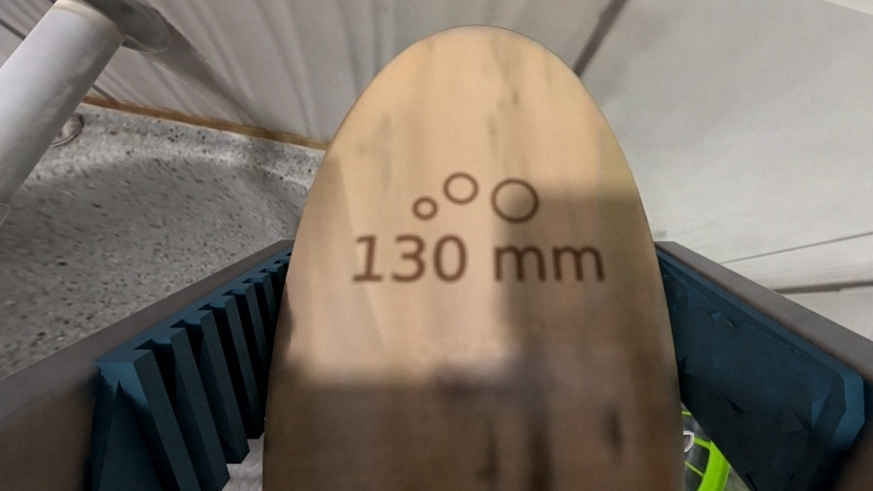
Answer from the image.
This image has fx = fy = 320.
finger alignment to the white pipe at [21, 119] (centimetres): left: 20.1 and up: 4.1
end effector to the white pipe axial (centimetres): 8.5
